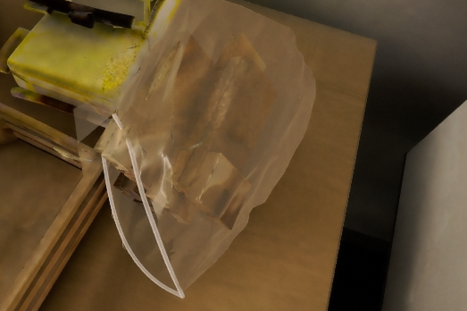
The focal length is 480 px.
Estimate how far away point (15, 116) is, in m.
0.334
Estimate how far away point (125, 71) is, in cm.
35.7
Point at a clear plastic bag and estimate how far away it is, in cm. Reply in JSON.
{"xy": [170, 168], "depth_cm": 28.6}
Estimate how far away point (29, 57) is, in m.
0.355
